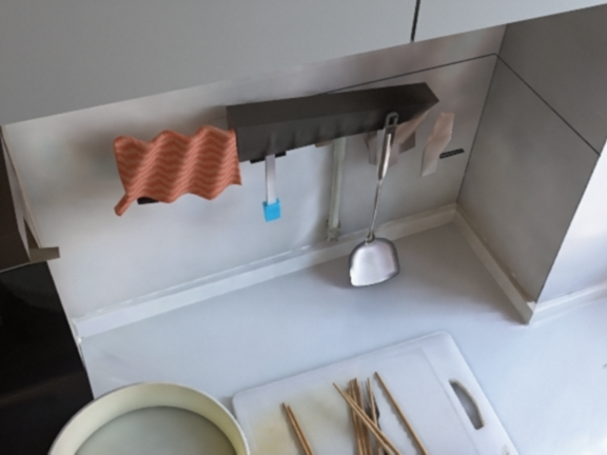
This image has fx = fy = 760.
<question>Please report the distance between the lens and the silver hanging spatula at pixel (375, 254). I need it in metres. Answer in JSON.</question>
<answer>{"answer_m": 1.40}</answer>
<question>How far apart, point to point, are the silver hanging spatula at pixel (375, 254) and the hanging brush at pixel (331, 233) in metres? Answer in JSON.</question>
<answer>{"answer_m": 0.09}</answer>
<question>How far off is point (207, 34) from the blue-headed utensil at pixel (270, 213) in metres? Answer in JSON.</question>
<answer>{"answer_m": 0.61}</answer>
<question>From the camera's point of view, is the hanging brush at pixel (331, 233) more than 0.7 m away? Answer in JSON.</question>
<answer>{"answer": true}</answer>
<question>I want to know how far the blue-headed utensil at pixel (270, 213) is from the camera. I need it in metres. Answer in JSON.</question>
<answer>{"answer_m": 1.22}</answer>
